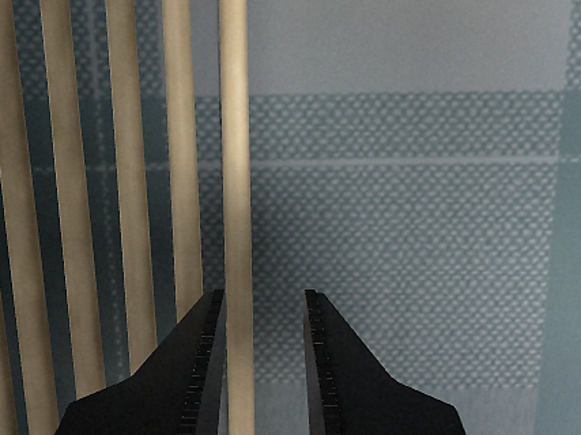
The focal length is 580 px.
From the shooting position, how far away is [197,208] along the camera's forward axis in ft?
0.365

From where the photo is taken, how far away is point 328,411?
0.058 m

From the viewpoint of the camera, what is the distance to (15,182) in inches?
4.22

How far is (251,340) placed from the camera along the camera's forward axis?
0.383ft

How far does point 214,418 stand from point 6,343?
0.067 meters

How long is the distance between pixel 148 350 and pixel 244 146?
46mm

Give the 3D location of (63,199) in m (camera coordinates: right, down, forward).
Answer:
(-0.043, -0.003, 0.108)

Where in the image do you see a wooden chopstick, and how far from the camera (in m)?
[40, 411], 0.117 m

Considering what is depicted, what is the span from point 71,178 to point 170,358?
2.11 inches

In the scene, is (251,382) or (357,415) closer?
(357,415)

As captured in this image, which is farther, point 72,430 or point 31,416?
point 31,416

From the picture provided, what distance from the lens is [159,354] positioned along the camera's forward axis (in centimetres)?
6.9

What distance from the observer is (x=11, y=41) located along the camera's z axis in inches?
4.06

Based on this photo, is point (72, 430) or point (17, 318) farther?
point (17, 318)

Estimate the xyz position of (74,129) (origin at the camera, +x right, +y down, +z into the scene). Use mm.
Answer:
(-40, -16, 106)

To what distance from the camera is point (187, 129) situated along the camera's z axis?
0.350ft

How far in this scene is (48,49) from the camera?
0.103m
